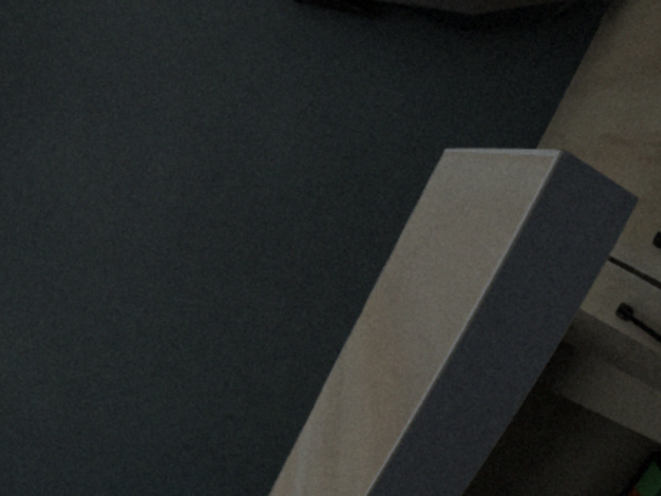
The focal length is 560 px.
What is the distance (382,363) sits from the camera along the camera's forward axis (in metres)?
0.146

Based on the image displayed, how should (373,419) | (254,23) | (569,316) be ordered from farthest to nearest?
(254,23), (373,419), (569,316)

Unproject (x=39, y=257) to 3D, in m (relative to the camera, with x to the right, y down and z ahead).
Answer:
(-0.647, 0.001, 1.127)

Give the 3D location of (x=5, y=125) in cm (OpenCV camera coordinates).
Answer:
(-71.6, -29.5, 107.7)

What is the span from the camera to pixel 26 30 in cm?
103.7

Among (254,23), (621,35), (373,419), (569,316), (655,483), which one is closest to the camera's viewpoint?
(569,316)

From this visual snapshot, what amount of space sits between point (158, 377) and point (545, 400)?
108.1cm

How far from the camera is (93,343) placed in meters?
1.156

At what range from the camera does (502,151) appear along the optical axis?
12.6cm

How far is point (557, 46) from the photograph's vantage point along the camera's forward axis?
988 mm

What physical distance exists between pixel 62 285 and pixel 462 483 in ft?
3.964

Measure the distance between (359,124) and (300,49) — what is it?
0.184m

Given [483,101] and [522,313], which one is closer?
[522,313]

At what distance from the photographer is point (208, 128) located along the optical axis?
3.475 feet

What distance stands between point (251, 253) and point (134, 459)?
0.590 meters

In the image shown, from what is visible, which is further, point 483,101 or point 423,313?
point 483,101

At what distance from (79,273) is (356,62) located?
2.354 feet

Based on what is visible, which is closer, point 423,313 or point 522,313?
point 522,313

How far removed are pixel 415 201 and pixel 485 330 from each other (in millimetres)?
984

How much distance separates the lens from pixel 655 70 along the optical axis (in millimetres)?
598

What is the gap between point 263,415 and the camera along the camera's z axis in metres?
1.164

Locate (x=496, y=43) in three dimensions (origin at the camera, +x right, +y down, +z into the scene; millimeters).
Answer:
(310, -403, 997)

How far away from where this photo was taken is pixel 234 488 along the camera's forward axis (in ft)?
3.953
